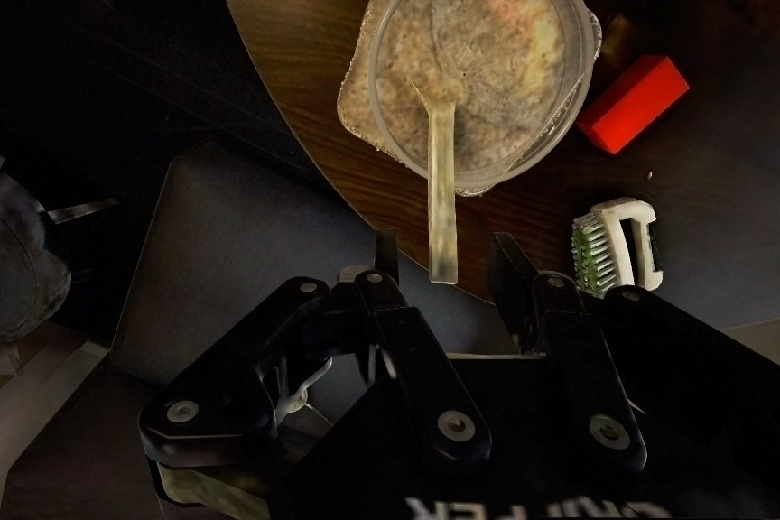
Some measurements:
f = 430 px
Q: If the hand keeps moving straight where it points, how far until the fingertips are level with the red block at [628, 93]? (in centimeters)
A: 15.4 cm
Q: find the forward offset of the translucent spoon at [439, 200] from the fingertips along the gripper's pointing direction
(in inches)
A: 0.6 in
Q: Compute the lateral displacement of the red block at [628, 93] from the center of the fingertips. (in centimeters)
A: right by 14.3 cm
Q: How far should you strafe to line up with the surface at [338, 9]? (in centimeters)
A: left by 4.9 cm
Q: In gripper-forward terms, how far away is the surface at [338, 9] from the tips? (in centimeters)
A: 17.8 cm
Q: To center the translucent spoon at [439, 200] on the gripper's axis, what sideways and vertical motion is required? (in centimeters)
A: right by 0.1 cm; up by 1.5 cm
